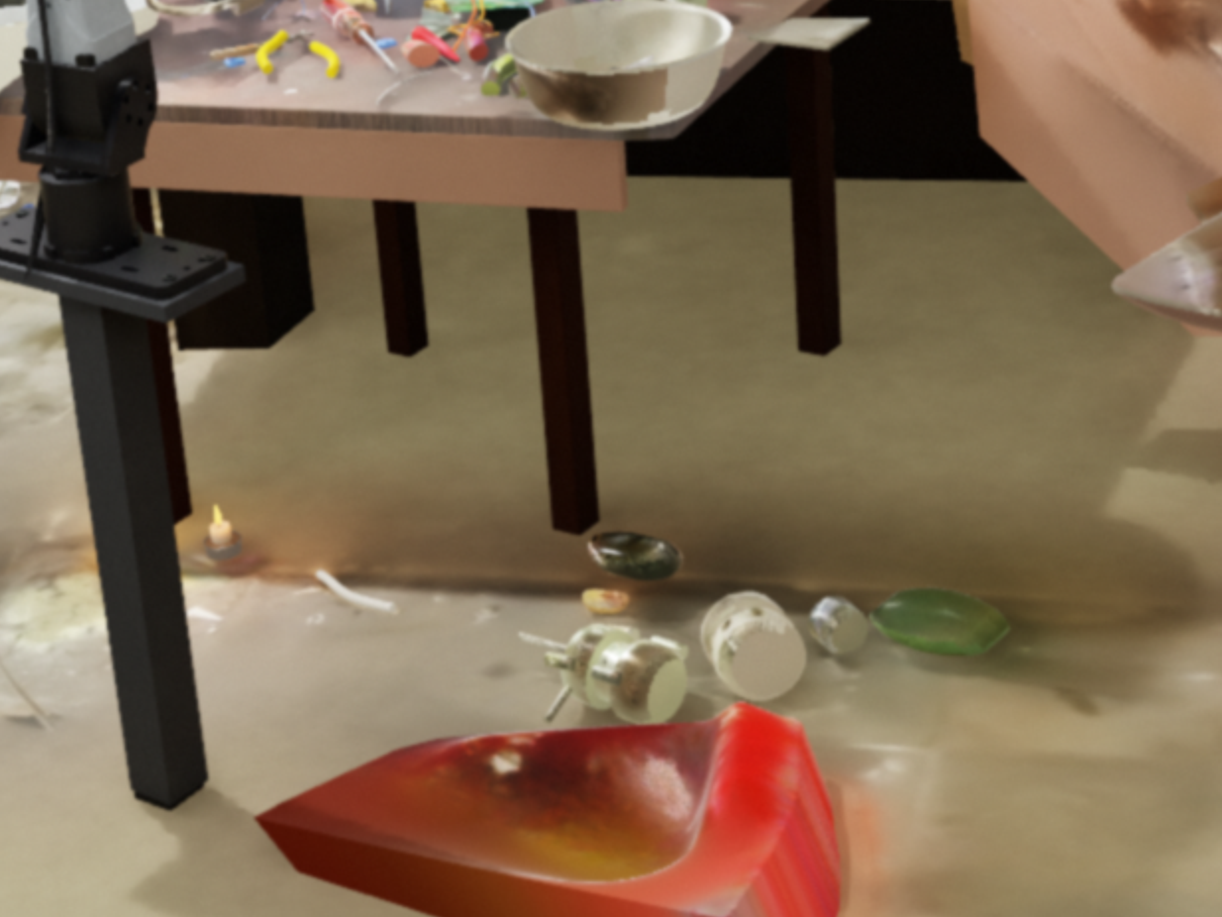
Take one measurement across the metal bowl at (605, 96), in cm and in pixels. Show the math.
True size ≈ 15.3 cm
Edge pixels: (517, 70), (722, 58)
Apparent size = √((722 − 517)² + (70 − 58)²) = 205 px
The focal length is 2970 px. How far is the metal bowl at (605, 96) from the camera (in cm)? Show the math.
Depth = focal length × true size / apparent size = 2970 × 15.3 / 205 = 221.7 cm
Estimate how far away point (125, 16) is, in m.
2.03
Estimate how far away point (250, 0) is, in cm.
256.5
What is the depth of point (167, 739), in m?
2.20
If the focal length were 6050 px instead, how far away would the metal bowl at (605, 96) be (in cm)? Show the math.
Depth = focal length × true size / apparent size = 6050 × 15.3 / 205 = 451.5 cm
